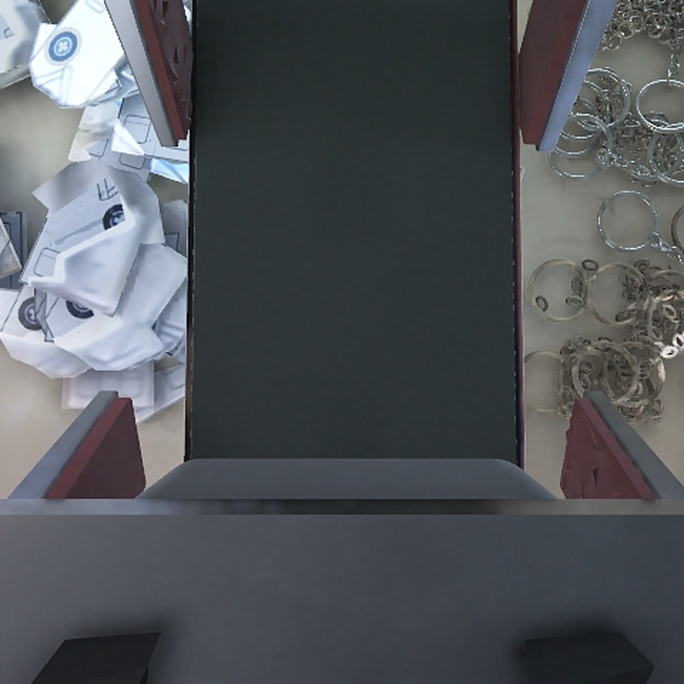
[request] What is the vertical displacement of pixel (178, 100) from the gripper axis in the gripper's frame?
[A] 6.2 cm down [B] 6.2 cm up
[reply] [B]
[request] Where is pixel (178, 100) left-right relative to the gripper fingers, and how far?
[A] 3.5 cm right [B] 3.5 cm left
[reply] [B]
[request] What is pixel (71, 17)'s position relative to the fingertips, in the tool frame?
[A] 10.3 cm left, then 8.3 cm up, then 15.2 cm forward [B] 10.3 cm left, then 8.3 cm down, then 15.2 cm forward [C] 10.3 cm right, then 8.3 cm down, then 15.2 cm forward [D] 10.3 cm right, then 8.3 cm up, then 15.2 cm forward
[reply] [A]
